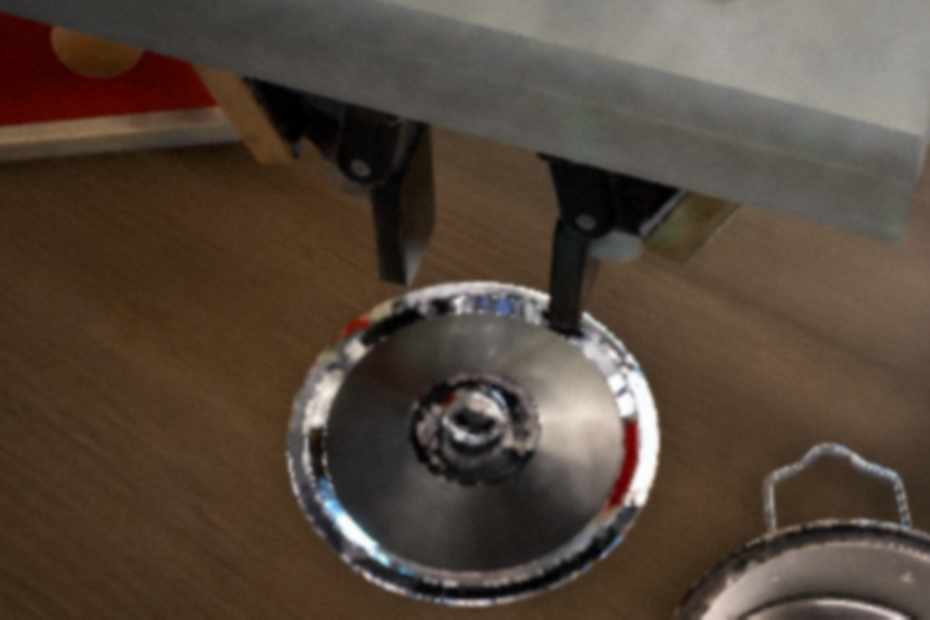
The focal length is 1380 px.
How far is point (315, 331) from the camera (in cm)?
38.7
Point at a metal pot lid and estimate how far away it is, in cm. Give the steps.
Pixel: (415, 440)
Opposite edges: (286, 444), (659, 444)
Size in pixels = 659 - 286 = 373 px
Physical size ≈ 9.8 cm
Distance = focal length · physical size / size in pixels = 1380 · 9.8 / 373 = 36.3 cm
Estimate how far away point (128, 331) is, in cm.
38.4
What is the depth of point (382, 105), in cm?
14.8
